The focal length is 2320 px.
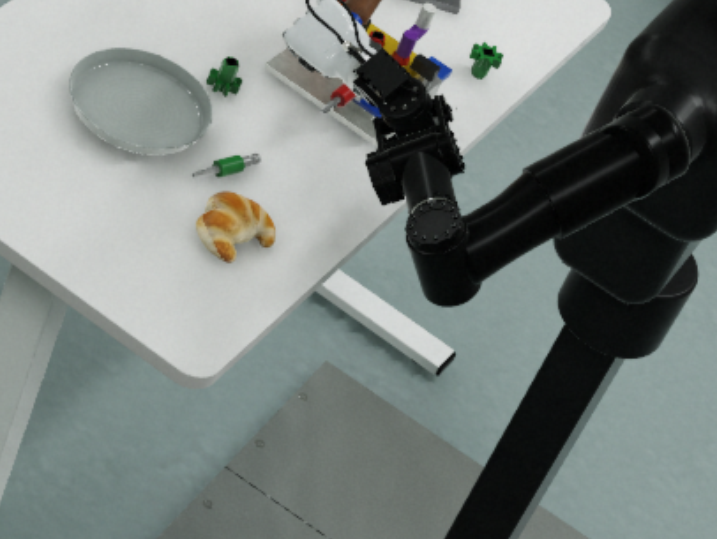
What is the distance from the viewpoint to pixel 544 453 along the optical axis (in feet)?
10.300

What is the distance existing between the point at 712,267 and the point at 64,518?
4.837 feet

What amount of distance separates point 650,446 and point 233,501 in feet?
2.635

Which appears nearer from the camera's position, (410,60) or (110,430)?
(410,60)

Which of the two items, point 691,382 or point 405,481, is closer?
point 405,481

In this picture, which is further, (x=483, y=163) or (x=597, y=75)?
(x=597, y=75)

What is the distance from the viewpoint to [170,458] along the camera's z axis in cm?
357.5

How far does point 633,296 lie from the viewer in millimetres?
2883

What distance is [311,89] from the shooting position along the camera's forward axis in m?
3.090

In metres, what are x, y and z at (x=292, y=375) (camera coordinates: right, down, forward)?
(-0.108, 0.173, 3.786)

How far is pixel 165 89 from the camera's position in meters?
2.993

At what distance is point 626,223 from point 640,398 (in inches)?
48.60

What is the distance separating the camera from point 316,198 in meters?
2.956

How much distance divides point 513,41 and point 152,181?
2.279 feet

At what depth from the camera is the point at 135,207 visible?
2835 mm

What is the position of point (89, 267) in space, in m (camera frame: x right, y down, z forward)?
(-0.319, -0.002, 2.737)

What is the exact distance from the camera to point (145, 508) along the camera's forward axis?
3.490 metres
